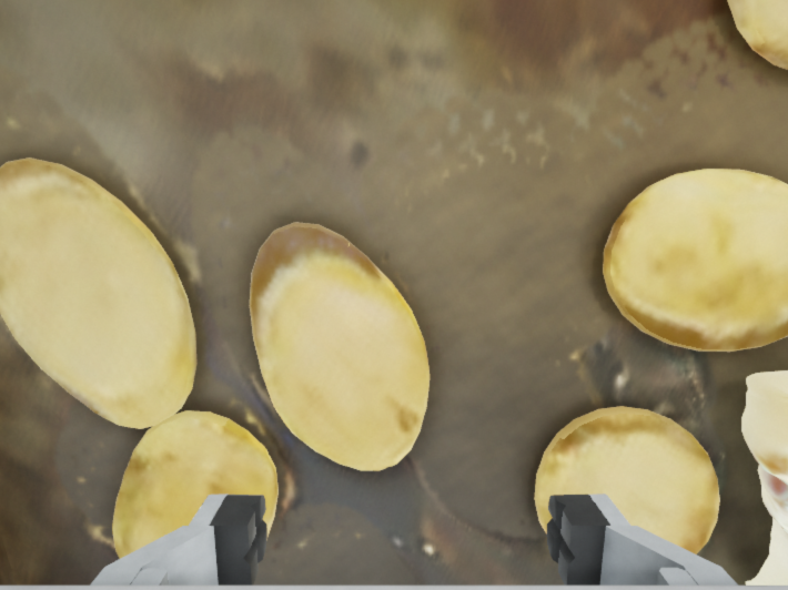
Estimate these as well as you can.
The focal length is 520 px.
Q1. How much space is there between your fingertips and the oval food disc located at (326,378)? (Unit: millimetres) Reply in plain English.
A1. Close to 78 mm.

Q2. Is the target, the spot at (283,160), left or right of where the fingers are? Reply in plain English.
A2. That's left.

Q3. How much should the hand move in the plane at right angles to the fingers to point right at the spot at (658,156)? (Unit: millimetres) Reply in plain English.
A3. The move is 100 mm right and 104 mm up.

Q4. Moving forward 40 mm along where it's aimed, does the hand stay short of the spot at (658,156)?
A4. yep

Q5. The spot at (344,314), relative to the gripper: left side or right side? Reply in plain English.
A5. That's left.

